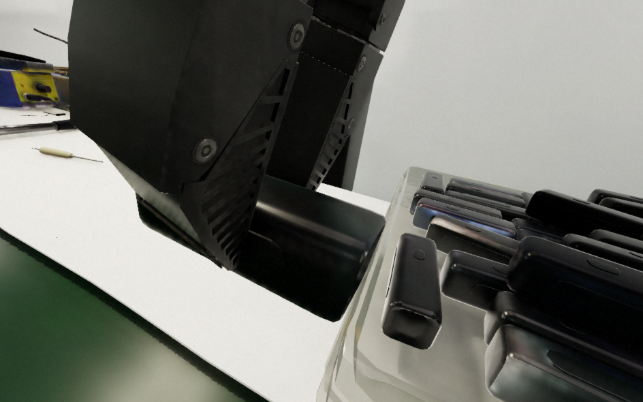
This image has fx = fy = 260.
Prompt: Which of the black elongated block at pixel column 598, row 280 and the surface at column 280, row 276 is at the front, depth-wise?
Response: The surface at column 280, row 276.

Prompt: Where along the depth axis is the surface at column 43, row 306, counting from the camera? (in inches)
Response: 7.2 inches.

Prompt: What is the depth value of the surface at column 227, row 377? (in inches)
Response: 6.2 inches.

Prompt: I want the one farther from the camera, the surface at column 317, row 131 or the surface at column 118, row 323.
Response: The surface at column 118, row 323.

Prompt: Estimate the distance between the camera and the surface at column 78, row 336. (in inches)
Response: 6.6 inches.

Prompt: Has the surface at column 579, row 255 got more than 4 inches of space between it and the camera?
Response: Yes.

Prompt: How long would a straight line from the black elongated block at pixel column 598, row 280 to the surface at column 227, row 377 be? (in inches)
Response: 8.5 inches.

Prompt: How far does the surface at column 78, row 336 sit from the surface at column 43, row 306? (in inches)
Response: 1.8 inches.

